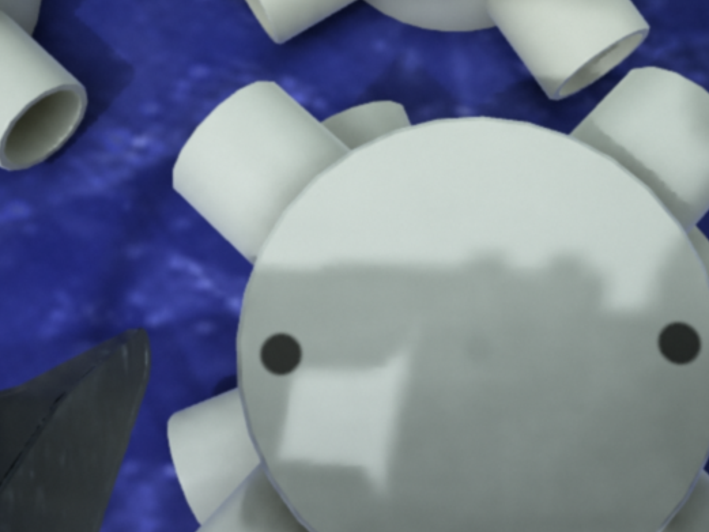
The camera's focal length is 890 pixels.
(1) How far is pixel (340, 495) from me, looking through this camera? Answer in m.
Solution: Approximately 0.12 m
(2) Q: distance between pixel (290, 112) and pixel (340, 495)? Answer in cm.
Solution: Approximately 6 cm
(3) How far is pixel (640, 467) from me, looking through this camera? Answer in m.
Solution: Approximately 0.12 m
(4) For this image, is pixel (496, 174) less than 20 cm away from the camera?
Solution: Yes
